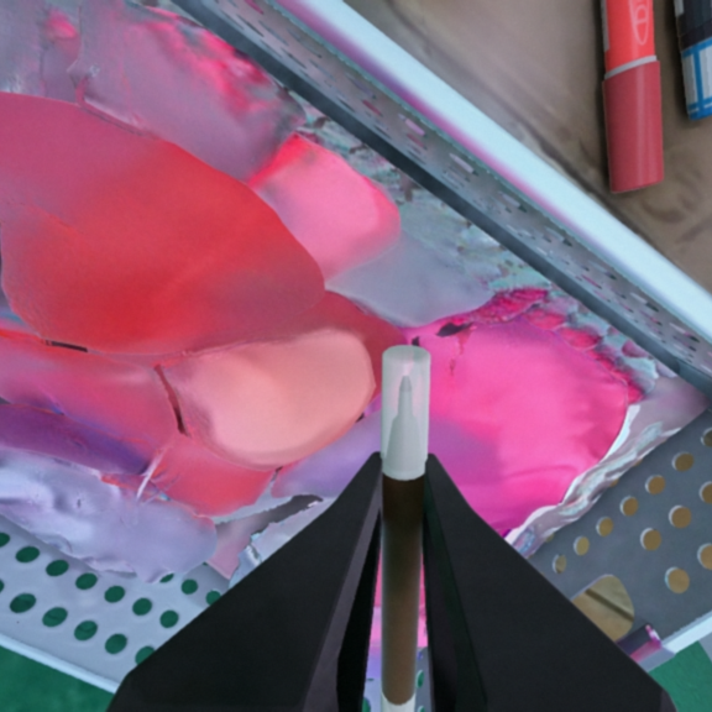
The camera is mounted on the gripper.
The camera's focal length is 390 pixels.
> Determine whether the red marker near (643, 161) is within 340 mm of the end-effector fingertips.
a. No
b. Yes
b
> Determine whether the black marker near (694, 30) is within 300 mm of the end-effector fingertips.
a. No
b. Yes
b
